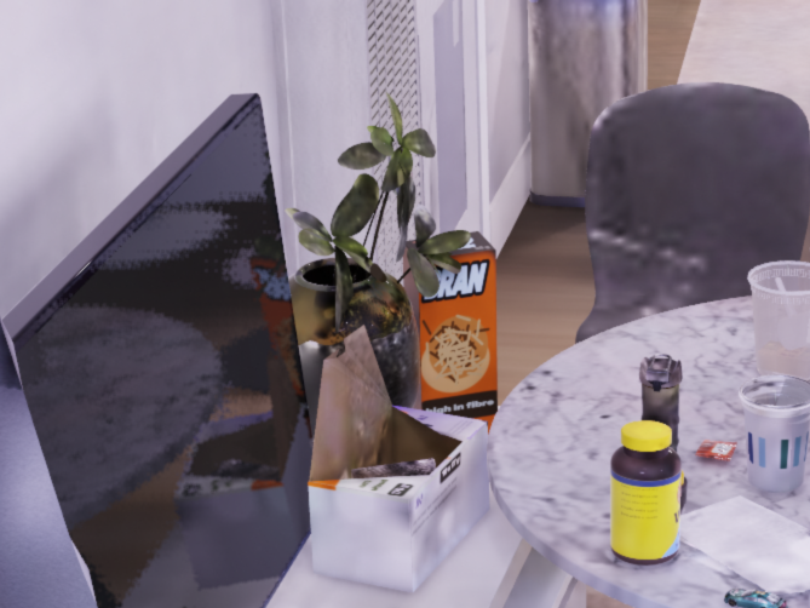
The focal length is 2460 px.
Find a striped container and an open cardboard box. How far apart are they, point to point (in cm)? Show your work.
Striped container: at (775, 445), depth ≈ 301.9 cm
Open cardboard box: at (350, 423), depth ≈ 322.7 cm
Gap in the image plane ≈ 52.6 cm
Depth gap = 322.7 - 301.9 = 20.8 cm
Straight-line distance = sqrt(gap in the image plane^2 + depth gap^2) = sqrt(52.6^2 + 20.8^2) = 56.6 cm
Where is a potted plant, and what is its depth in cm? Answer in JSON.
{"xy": [323, 316], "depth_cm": 329.8}
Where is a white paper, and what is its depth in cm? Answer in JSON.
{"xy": [779, 571], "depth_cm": 286.5}
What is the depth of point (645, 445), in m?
2.841
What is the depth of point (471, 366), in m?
3.492
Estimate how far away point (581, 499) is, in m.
3.061
